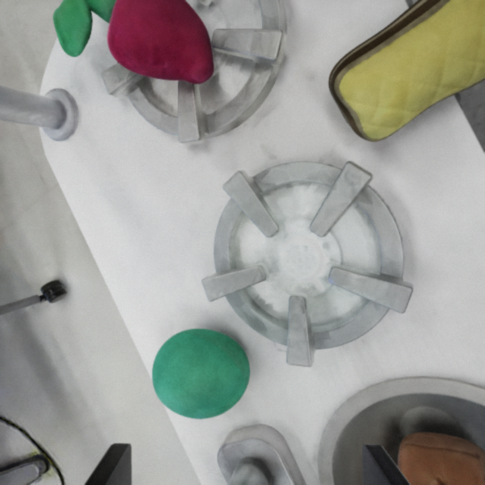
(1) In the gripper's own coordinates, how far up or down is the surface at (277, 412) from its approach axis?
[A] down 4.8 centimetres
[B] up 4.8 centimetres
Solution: A
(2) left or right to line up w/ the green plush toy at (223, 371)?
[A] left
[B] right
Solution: A
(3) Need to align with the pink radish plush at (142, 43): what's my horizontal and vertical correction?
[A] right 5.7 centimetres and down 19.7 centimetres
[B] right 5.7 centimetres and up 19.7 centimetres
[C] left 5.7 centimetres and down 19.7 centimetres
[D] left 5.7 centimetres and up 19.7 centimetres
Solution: D
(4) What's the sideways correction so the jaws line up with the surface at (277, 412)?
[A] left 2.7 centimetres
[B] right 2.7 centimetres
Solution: B
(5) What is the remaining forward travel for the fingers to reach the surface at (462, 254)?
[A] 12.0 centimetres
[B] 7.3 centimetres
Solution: B
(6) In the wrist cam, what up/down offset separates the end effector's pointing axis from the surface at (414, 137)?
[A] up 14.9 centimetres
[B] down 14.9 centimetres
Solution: A
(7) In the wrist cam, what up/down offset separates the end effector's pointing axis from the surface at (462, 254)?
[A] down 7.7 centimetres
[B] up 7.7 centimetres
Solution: B
